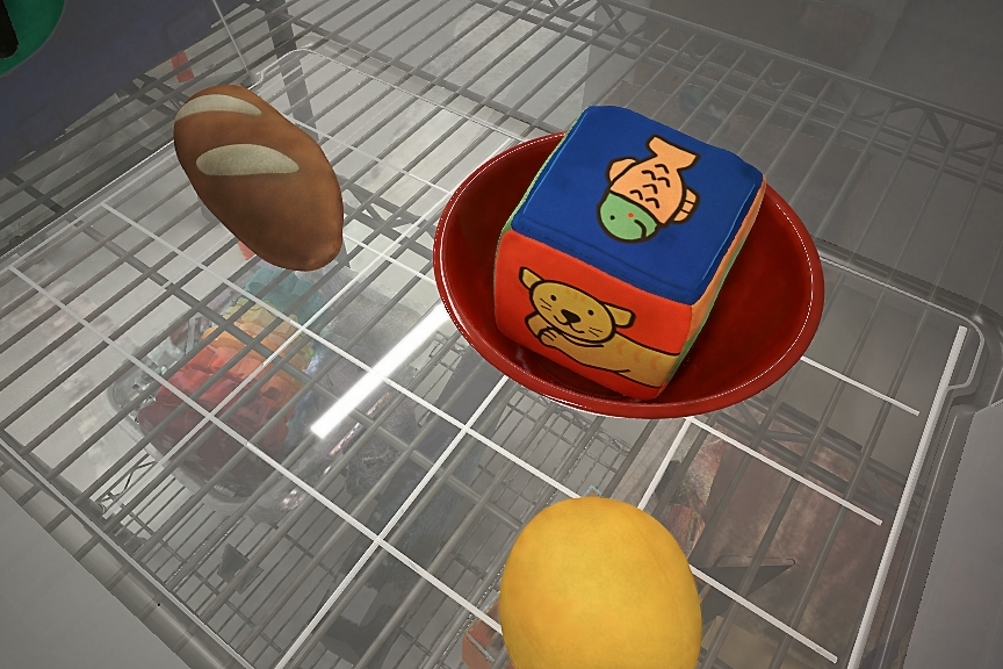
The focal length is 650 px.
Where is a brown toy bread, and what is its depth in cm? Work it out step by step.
Pixel: (295, 181)
Edges: (218, 221), (307, 132)
Span in the image = sqrt((307 - 218)^2 + (221 - 132)^2) = 126 px
Actual span: about 6.5 cm
Distance from the camera = focal length * actual span / span in the image = 650 * 6.5 / 126 = 33.5 cm
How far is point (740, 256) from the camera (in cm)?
30.6
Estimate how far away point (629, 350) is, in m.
0.252
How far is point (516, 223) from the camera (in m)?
0.240
